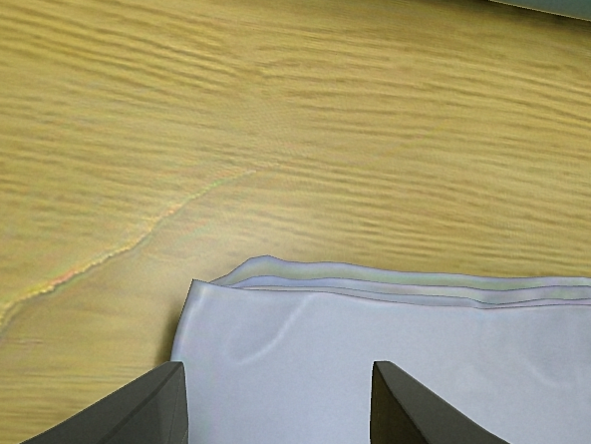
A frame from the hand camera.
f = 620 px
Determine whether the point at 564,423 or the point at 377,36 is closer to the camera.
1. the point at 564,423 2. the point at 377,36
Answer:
1.
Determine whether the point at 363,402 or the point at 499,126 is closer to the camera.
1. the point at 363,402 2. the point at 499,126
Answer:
1.
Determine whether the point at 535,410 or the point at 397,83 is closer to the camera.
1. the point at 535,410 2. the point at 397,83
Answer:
1.
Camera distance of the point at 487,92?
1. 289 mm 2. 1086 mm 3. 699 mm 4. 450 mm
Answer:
1.
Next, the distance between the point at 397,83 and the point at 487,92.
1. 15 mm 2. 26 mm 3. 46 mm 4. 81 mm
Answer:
3.
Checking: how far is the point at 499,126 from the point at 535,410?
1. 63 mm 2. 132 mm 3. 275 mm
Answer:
2.
